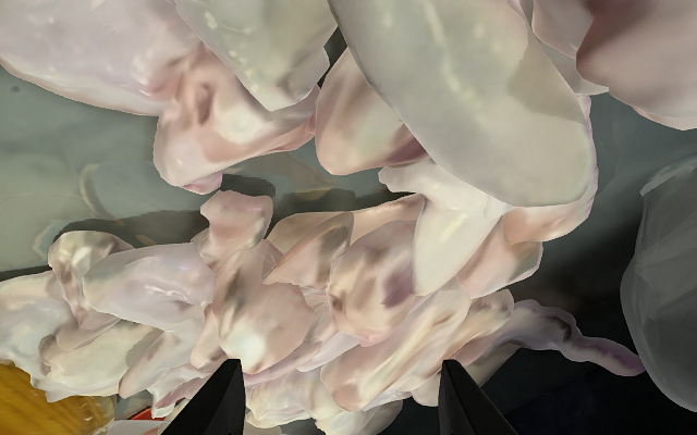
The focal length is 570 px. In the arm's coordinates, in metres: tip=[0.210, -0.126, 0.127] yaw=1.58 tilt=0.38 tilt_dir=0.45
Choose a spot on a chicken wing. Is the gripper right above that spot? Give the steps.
Chicken wing: at (138, 284)
Where the gripper would land: (294, 100)
Gap right in the picture ~ -0.077 m
Gap up in the picture ~ -0.098 m
Picture right, in the arm's axes = (cos(yaw), sin(yaw)) = (cos(1.58), sin(1.58)) = (-0.009, 1.000)
Picture up, in the arm's axes = (-sin(yaw), cos(yaw)) = (-1.000, -0.009)
Move = gap right * picture right + gap up * picture up = -0.077 * (-0.009, 1.000) + (-0.098) * (-1.000, -0.009) = (0.099, -0.076) m
New position = tip + move = (0.210, -0.126) + (0.099, -0.076) = (0.309, -0.202) m
Distance to move = sqrt(0.099**2 + (-0.076)**2) = 0.125 m
Lined up (within 0.02 m)? 0.125 >= 0.02, so no
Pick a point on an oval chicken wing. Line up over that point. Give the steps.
Oval chicken wing: at (462, 70)
Where the gripper would land: (294, 100)
Gap right in the picture ~ 0.034 m
Gap up in the picture ~ 0.043 m
Picture right, in the arm's axes = (cos(yaw), sin(yaw)) = (cos(1.58), sin(1.58)) = (-0.009, 1.000)
Picture up, in the arm's axes = (-sin(yaw), cos(yaw)) = (-1.000, -0.009)
Move = gap right * picture right + gap up * picture up = 0.034 * (-0.009, 1.000) + 0.043 * (-1.000, -0.009) = (-0.043, 0.034) m
New position = tip + move = (0.210, -0.126) + (-0.043, 0.034) = (0.167, -0.092) m
Distance to move = sqrt((-0.043)**2 + 0.034**2) = 0.055 m
Lined up before the move (within 0.02 m)? 0.055 >= 0.02, so no
